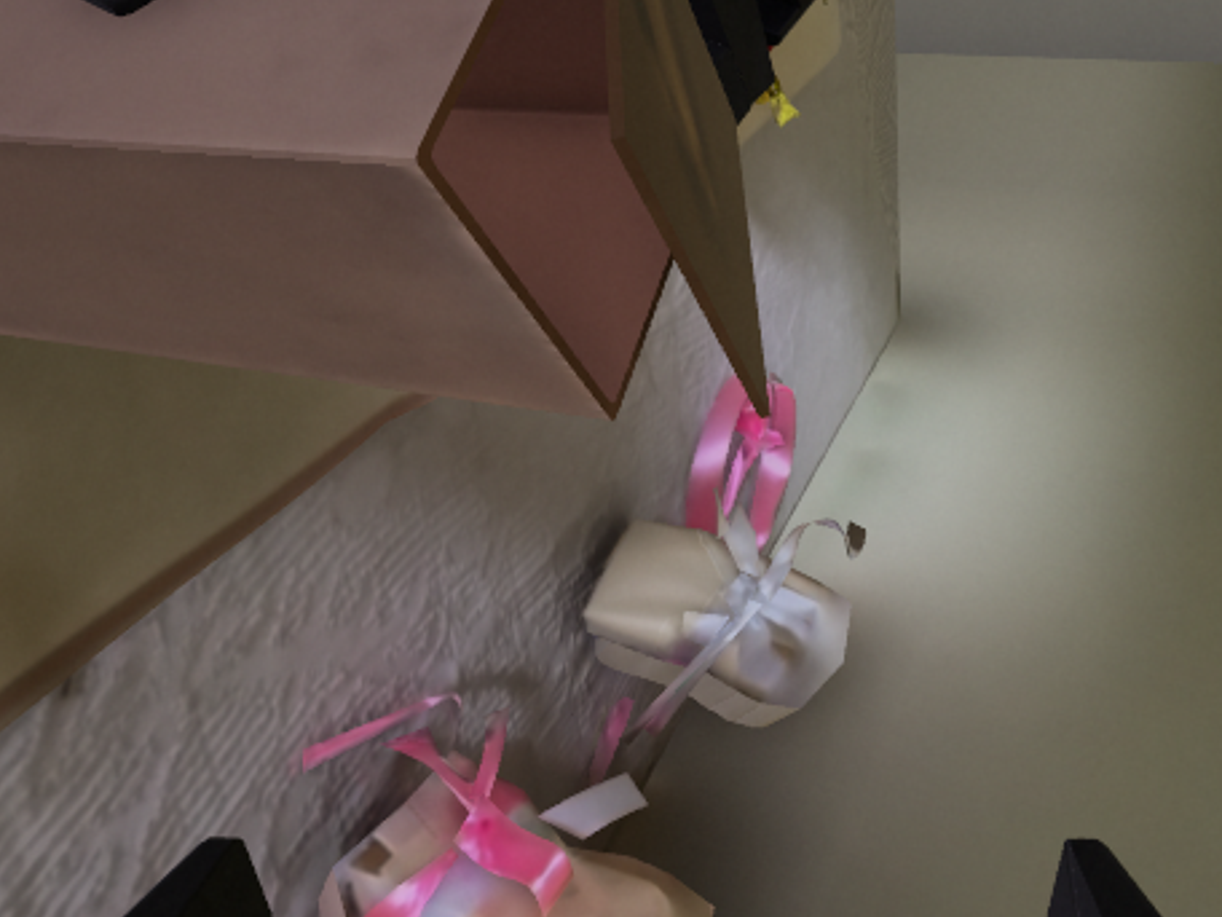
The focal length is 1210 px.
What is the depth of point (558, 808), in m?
0.454
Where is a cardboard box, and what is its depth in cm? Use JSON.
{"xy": [403, 170], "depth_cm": 13.8}
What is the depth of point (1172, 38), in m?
1.791
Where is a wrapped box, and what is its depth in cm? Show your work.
Location: (644, 620)
Edges: (595, 649), (822, 582)
Apparent size = √((822 − 595)² + (649 − 582)²) = 237 px
Actual size ≈ 12.2 cm
Depth = focal length × actual size / apparent size = 1210 × 12.2 / 237 = 62.3 cm
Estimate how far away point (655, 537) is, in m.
0.634
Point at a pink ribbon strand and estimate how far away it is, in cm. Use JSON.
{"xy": [312, 754], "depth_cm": 43.5}
